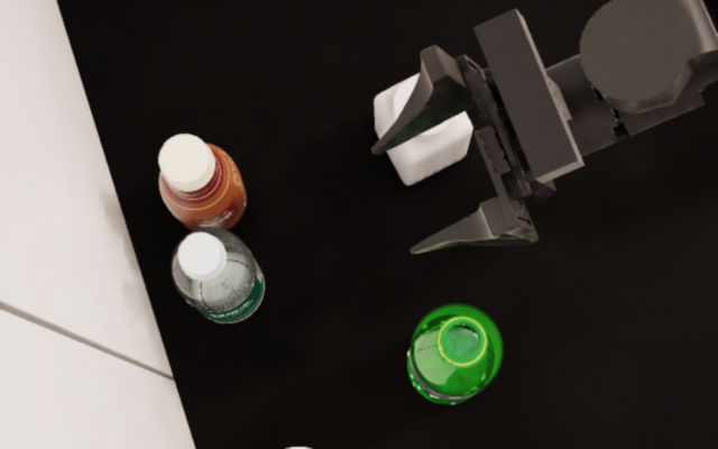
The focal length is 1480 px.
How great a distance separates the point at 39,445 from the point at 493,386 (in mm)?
582

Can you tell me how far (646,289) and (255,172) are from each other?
0.322 m

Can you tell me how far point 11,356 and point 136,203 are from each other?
1.842ft

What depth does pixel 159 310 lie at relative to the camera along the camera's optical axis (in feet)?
3.815

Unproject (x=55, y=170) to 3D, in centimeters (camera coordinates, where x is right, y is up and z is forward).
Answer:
(-18.6, 3.3, 90.7)

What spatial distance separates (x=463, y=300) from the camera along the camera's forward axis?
3.806 ft

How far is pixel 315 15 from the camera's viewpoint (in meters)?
1.200

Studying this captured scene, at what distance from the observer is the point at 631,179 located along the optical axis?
117.4cm

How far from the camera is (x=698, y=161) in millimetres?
1175

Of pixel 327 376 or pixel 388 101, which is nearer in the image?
pixel 388 101

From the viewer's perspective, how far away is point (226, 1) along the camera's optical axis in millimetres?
1203

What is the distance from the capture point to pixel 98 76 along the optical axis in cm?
119.4

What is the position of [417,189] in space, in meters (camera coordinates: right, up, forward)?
(0.047, 0.028, 1.175)

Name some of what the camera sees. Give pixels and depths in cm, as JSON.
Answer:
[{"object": "green soda bottle", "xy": [469, 349], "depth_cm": 108.9}]

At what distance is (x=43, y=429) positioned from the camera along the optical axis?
2.082 feet

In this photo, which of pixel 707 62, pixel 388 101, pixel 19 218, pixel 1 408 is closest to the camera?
pixel 1 408

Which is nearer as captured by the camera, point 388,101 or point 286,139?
point 388,101

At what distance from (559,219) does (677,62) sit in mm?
400
